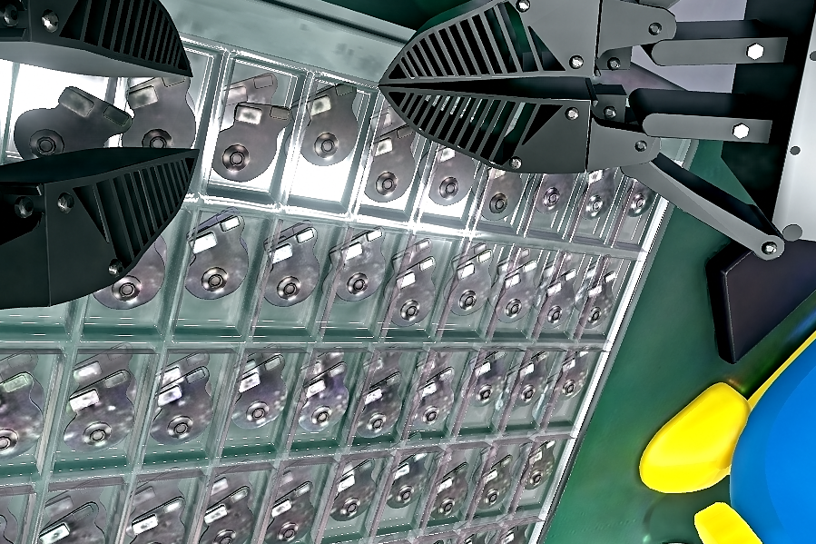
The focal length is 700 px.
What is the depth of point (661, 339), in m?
0.375
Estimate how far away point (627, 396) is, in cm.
37.7
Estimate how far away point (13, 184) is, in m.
0.120
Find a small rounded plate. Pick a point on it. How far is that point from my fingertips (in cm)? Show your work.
Where the fingertips would meet: at (146, 113), depth ≈ 18.1 cm
Small rounded plate: at (253, 133), depth ≈ 21.4 cm
Forward = object depth − fingertip depth = 21.4 − 18.1 = 3.3 cm
Right of the fingertips ≈ 2.1 cm
Down from the fingertips ≈ 0.2 cm
Total distance = √(forward² + right² + down²) = √(3.3² + 2.1² + 0.2²) = 3.9 cm
